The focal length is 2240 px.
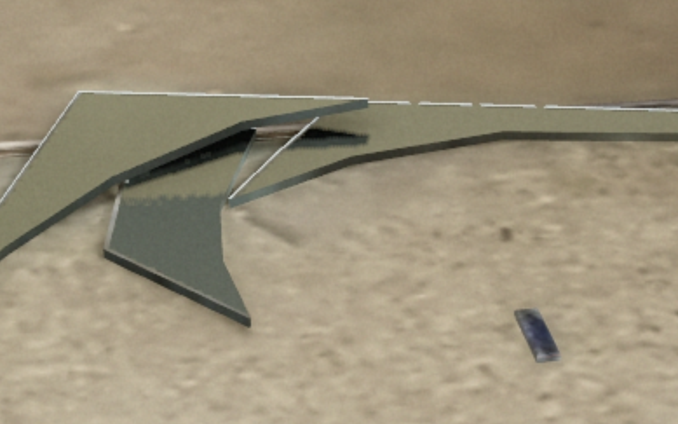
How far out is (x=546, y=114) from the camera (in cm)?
53.8

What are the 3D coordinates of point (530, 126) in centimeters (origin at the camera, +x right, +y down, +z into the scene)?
(4.6, -2.0, 53.3)

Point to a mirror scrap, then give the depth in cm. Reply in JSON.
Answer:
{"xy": [159, 243], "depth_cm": 49.0}

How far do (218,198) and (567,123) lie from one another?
0.088 metres

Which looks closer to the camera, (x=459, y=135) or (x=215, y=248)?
(x=215, y=248)

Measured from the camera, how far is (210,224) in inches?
19.56

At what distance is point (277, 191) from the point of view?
0.513 metres

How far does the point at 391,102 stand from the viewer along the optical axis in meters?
0.544

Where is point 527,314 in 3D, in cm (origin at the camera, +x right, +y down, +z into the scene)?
(3.9, 2.1, 46.5)

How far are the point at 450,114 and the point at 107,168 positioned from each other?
8.5 centimetres

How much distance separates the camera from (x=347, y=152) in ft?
1.718

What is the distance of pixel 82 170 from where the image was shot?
51.4 centimetres

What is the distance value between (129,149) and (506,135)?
0.292 feet

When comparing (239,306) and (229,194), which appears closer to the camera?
(239,306)

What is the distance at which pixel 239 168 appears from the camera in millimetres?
520

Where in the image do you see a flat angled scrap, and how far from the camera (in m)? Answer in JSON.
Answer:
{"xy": [337, 133], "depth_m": 0.531}

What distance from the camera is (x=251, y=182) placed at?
0.512 m
